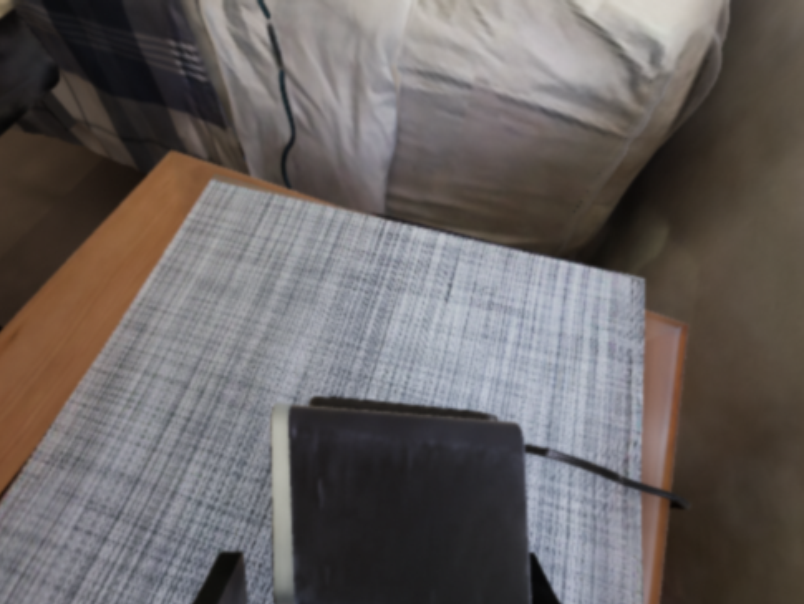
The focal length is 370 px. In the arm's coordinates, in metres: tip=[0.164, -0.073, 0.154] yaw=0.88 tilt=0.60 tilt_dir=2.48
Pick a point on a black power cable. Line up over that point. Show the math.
Black power cable: at (532, 450)
Where the gripper would land: (381, 529)
Error right in the image ≈ 0.072 m
Error up in the image ≈ 0.035 m
Image right, in the arm's axes = (cos(yaw), sin(yaw)) = (cos(0.88), sin(0.88)) = (0.637, 0.771)
Image up, in the arm's axes = (-sin(yaw), cos(yaw)) = (-0.771, 0.637)
Move = error right * image right + error up * image up = 0.072 * (0.637, 0.771) + 0.035 * (-0.771, 0.637) = (0.019, 0.078) m
New position = tip + move = (0.164, -0.073) + (0.019, 0.078) = (0.183, 0.005) m
Length of the move = sqrt(0.019^2 + 0.078^2) = 0.080 m
Lined up before the move (within 0.02 m)? 0.080 >= 0.02, so no
